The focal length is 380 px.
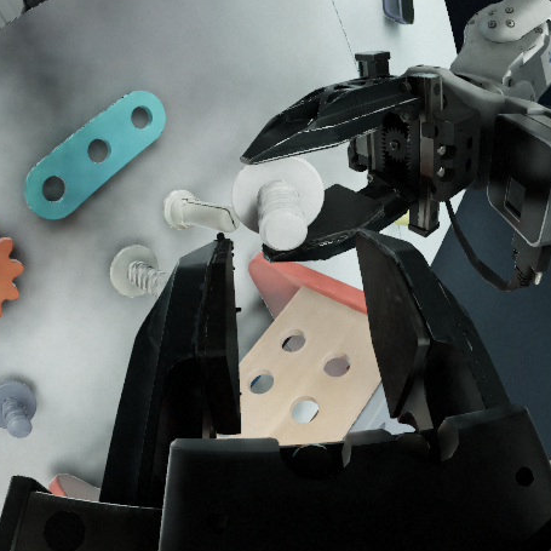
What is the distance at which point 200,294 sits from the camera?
2.77 inches

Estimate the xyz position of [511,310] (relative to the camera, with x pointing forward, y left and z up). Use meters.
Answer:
(0.577, -0.411, -0.062)

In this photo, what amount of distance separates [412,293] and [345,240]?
0.256 feet

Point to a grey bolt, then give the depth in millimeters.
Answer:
[18, 405], 177 millimeters

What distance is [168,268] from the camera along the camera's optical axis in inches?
10.37

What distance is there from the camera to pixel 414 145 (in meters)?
0.152

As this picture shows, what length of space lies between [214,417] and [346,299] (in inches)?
7.52

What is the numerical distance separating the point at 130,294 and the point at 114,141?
0.096 meters

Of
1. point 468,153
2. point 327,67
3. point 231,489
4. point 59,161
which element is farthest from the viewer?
point 327,67

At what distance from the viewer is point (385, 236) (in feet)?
0.309

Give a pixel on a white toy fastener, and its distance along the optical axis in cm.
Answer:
(189, 213), 23.4 cm

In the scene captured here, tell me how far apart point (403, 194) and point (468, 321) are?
108 millimetres

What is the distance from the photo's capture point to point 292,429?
21.2cm

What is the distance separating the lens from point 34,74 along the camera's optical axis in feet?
0.523

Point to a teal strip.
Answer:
(78, 160)

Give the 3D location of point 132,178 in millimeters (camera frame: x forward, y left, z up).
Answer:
(225, 90, 62)

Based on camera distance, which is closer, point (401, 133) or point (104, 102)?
point (401, 133)

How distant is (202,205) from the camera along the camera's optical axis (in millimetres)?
231

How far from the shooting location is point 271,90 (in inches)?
11.51

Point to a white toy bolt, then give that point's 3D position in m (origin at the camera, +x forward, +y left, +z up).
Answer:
(286, 200), at (0.120, -0.004, 0.024)

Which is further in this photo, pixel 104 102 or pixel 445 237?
pixel 445 237
